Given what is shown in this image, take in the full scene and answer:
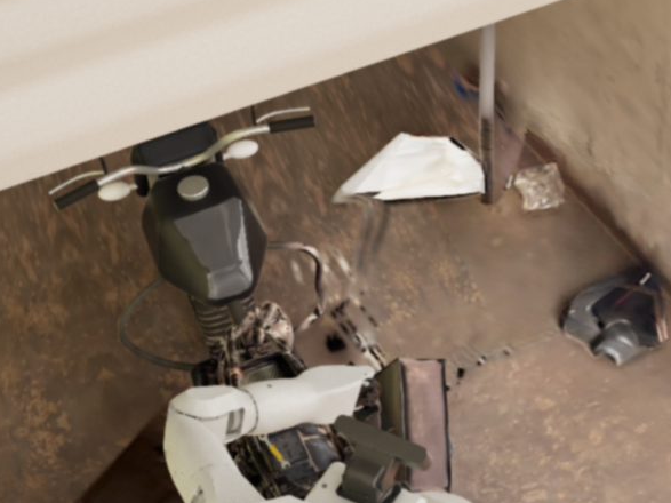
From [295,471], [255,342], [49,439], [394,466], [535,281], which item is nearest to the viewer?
[394,466]

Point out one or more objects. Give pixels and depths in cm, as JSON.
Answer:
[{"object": "white crumpled sheet", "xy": [393, 177], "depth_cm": 583.4}, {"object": "dark grey cover", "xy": [625, 325], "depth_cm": 548.3}, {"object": "motorcycle", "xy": [198, 188], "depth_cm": 472.6}]

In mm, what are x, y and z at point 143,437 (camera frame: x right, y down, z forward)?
(-553, 535, 5327)

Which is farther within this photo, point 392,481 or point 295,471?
point 295,471

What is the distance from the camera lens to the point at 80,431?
5.354m

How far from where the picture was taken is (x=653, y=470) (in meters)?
5.154

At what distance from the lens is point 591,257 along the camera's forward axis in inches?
228.48

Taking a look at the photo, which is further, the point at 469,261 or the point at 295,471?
the point at 469,261

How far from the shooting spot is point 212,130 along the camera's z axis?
4868 mm

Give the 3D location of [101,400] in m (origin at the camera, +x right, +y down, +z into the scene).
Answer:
(-0.688, 0.438, 5.439)

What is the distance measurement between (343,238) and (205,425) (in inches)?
94.90

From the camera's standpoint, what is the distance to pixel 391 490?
311.2 cm

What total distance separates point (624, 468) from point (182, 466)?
6.925 feet

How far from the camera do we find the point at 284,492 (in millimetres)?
4095

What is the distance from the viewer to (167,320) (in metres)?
5.674

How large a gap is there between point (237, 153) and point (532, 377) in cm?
115.7

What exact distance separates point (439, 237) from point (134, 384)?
1.110 metres

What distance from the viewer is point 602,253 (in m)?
5.816
